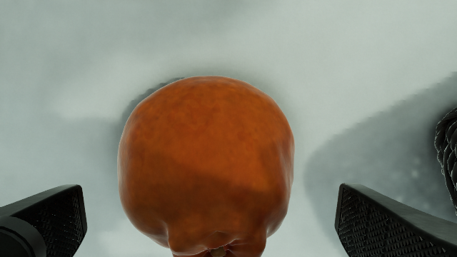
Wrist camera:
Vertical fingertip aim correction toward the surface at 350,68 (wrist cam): up
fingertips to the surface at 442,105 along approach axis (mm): 55
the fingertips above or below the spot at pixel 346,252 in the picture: above
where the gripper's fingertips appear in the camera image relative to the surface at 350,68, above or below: below
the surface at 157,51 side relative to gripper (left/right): left
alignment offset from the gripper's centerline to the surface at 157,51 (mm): 29 to the left, 61 up
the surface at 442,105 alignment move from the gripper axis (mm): 125 to the right, 32 up
